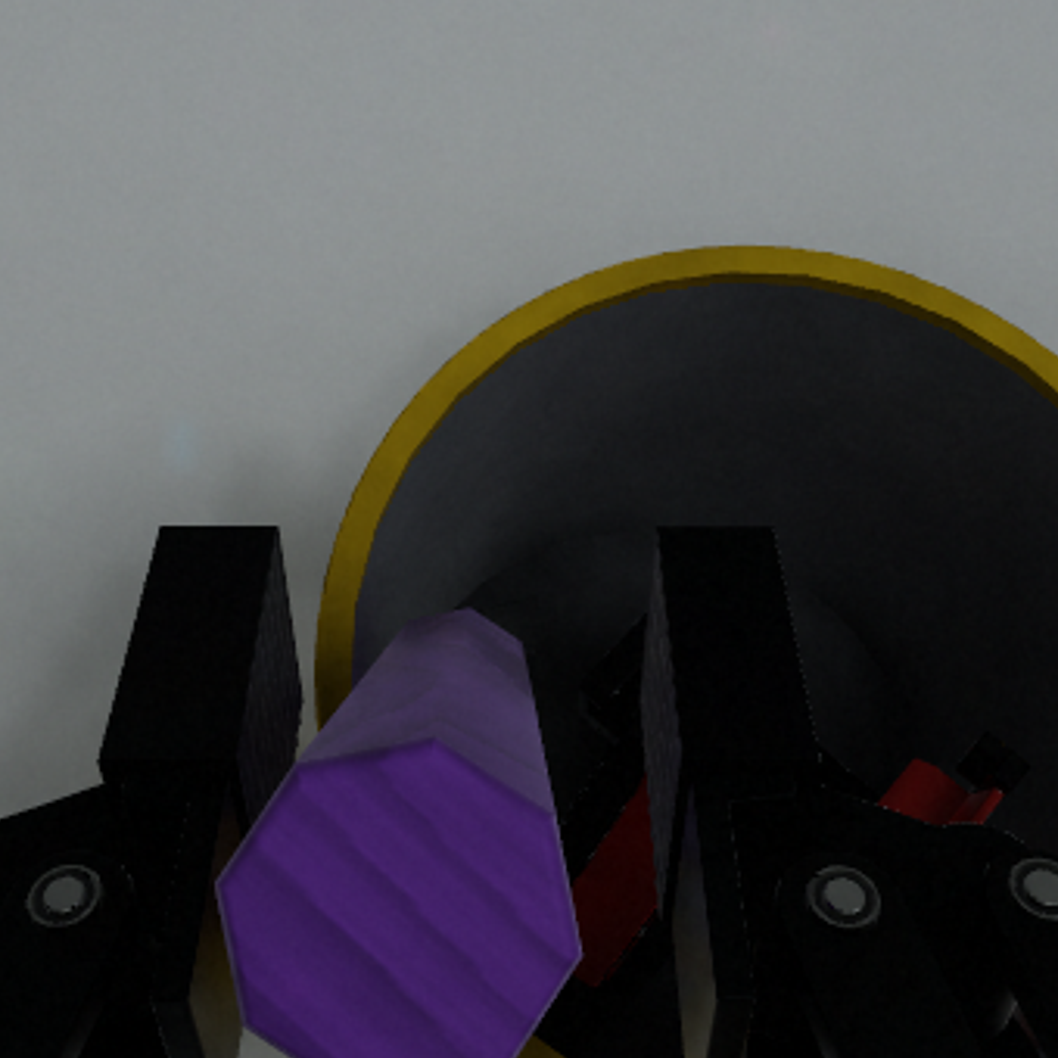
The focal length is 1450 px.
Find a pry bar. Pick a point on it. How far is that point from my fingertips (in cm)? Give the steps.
Where the fingertips would meet: at (466, 626), depth ≈ 10.2 cm
Pry bar: at (399, 922), depth ≈ 5.8 cm
Forward = object depth - fingertip depth = 5.8 - 10.2 = -4.4 cm
Right of the fingertips ≈ -0.1 cm
Down from the fingertips ≈ 0.7 cm
Straight-line distance = √(forward² + right² + down²) = √((-4.4)² + (-0.1)² + 0.7²) = 4.5 cm
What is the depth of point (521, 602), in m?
0.19
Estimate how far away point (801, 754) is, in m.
0.08
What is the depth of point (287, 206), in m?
0.22
